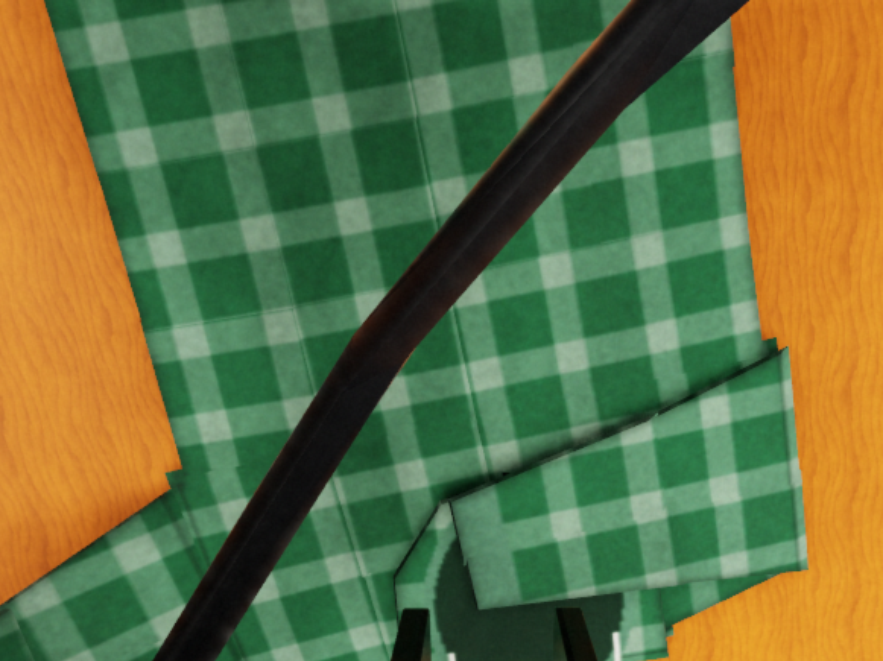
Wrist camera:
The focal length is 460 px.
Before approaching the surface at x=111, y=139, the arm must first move 0.155 metres to the left and 0.155 metres up.
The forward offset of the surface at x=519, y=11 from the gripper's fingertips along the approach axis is 0.096 metres.
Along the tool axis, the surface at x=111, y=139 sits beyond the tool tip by 0.091 metres.
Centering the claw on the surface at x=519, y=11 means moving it 0.012 metres to the right and 0.206 metres up.
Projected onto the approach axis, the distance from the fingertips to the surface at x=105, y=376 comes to 0.097 metres.
